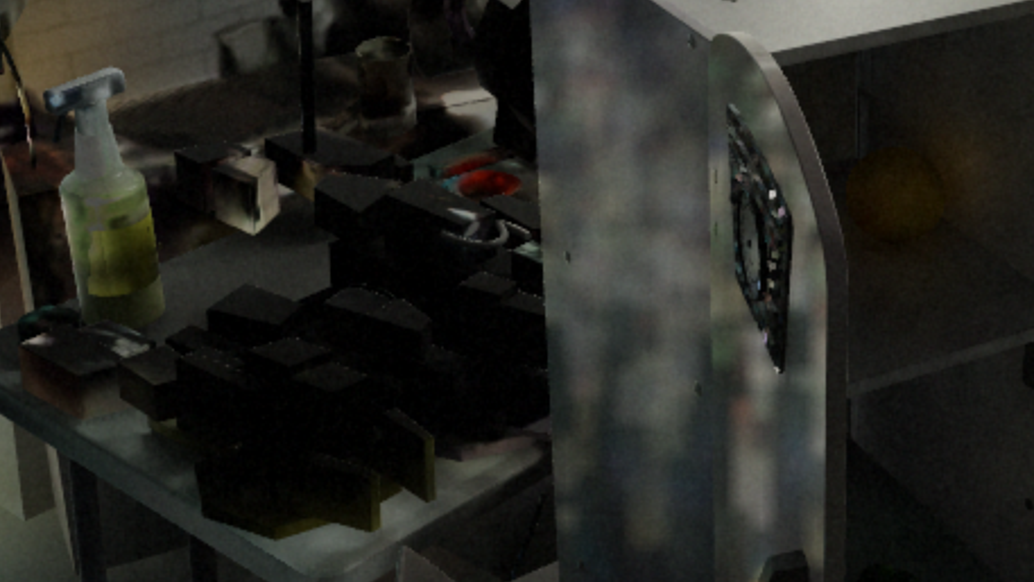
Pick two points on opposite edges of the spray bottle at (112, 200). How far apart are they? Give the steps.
Real size ≈ 8.3 cm
Edge pixels: (63, 209), (146, 194)
Size in the image = √((146 - 63)² + (209 - 194)²) = 84 px
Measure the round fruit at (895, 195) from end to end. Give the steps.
Real size ≈ 6.6 cm
Edge pixels: (846, 195), (945, 195)
Size in the image = 945 - 846 = 99 px
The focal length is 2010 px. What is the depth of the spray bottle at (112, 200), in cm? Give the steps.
Distance from the camera = focal length × real size / size in the image = 2010 × 8.3 / 84 = 198.6 cm
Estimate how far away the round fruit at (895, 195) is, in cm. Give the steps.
Distance from the camera = focal length × real size / size in the image = 2010 × 6.6 / 99 = 134.0 cm
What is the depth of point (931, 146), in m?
1.395
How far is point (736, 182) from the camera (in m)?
1.010
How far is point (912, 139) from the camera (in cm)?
141.5
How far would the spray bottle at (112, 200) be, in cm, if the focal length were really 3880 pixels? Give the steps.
Distance from the camera = focal length × real size / size in the image = 3880 × 8.3 / 84 = 383.4 cm
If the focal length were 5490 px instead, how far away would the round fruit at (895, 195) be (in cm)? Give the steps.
Distance from the camera = focal length × real size / size in the image = 5490 × 6.6 / 99 = 366.0 cm
